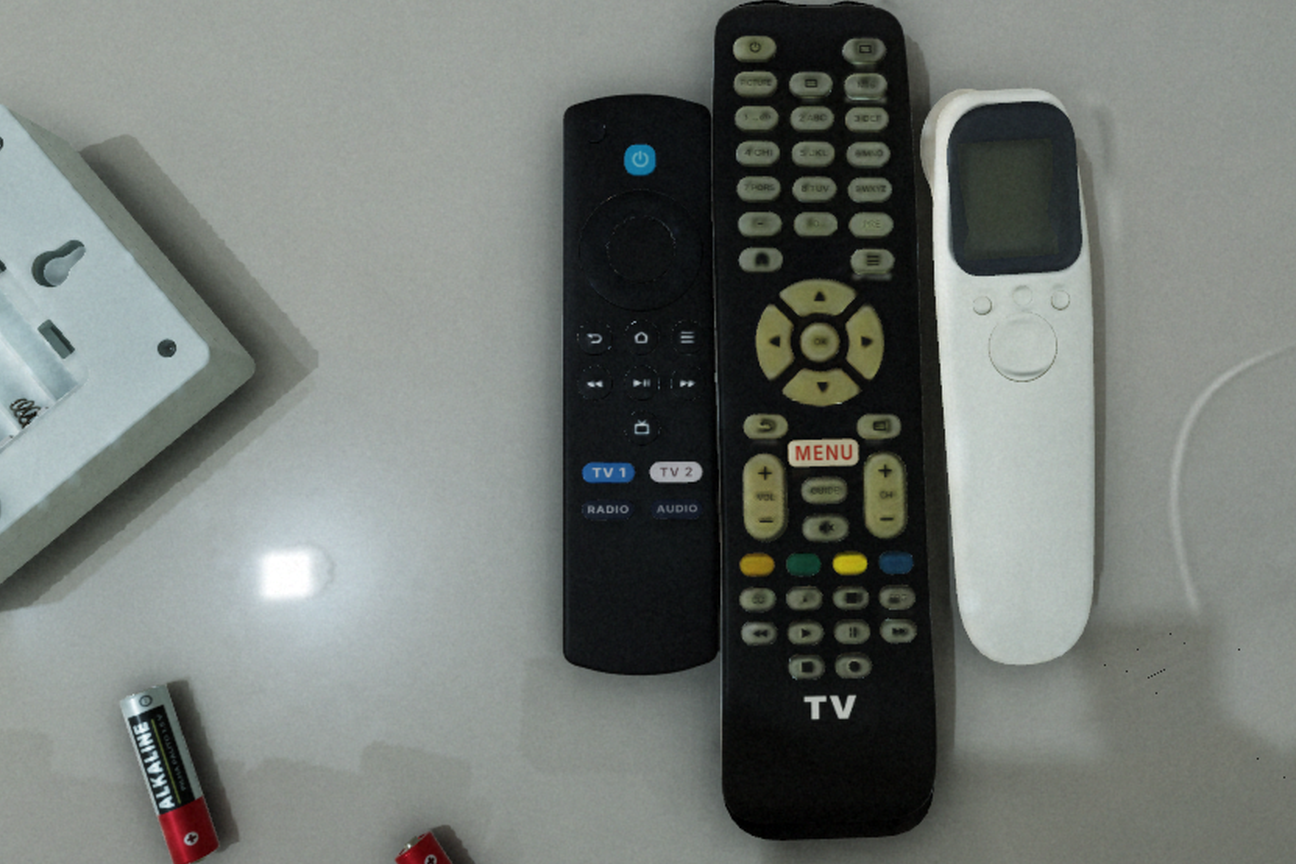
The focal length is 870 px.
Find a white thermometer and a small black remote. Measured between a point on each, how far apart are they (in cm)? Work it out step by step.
White thermometer: at (1034, 562), depth ~ 20.6 cm
Small black remote: at (616, 555), depth ~ 20.9 cm
Difference across the image ~ 10.0 cm
Depth difference = 20.9 - 20.6 = 0.3 cm
Distance = sqrt(difference across the image**2 + depth difference**2) = sqrt(10.0**2 + 0.3**2) = 10.0 cm
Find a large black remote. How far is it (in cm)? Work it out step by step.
Pixel: (861, 526)
Opposite edges: (817, 4), (830, 838)
Size in the image = sqrt((830 - 817)**2 + (838 - 4)**2) = 834 px
Physical size ~ 20.7 cm
Depth = focal length * physical size / size in the image = 870 * 20.7 / 834 = 21.6 cm
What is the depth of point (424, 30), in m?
0.23
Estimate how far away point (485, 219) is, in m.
0.23
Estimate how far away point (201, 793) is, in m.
0.22
